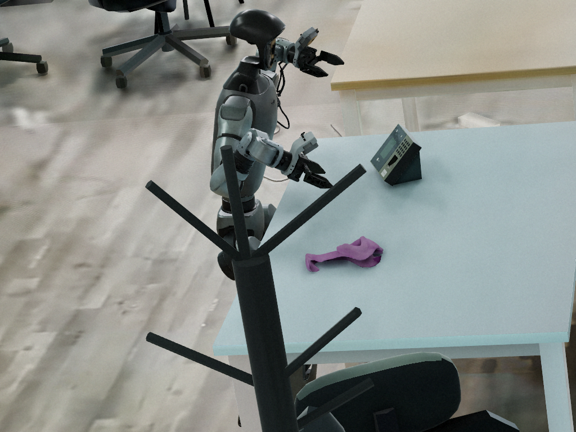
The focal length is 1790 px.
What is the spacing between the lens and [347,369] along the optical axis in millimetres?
3012

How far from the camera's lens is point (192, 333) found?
576.8 cm

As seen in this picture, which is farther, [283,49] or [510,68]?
[510,68]

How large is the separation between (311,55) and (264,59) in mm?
359

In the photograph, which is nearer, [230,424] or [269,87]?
[269,87]

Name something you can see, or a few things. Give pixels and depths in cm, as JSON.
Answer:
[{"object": "purple cloth", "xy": [345, 252], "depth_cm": 431.1}]

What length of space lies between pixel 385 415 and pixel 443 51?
109.25 inches

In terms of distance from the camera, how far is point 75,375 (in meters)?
5.626

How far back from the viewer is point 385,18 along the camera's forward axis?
599.3 cm

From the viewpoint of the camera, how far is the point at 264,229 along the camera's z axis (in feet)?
15.895

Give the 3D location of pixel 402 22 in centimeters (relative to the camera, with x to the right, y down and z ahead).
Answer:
(38.0, -64.4, 593.6)

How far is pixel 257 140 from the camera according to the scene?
428.2cm

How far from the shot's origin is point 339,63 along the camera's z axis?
4.872 meters

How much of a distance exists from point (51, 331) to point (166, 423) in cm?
82.2

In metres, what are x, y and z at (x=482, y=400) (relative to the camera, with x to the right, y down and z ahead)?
(0.558, 0.528, 5.121)

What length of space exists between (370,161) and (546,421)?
0.884 m

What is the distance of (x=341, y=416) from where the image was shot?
3.004 m

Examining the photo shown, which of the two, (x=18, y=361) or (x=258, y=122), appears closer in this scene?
(x=258, y=122)
